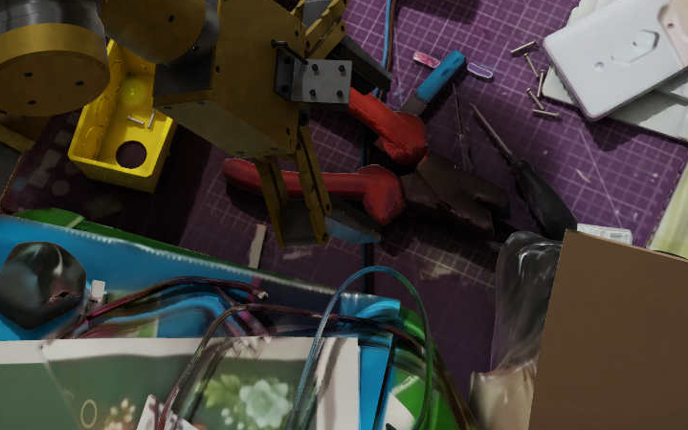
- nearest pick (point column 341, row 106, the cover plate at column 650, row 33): point column 341, row 106
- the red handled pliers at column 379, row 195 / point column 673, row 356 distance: 0.30 meters
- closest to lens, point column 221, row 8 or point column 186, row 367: point column 221, row 8
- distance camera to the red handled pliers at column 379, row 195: 1.50 meters
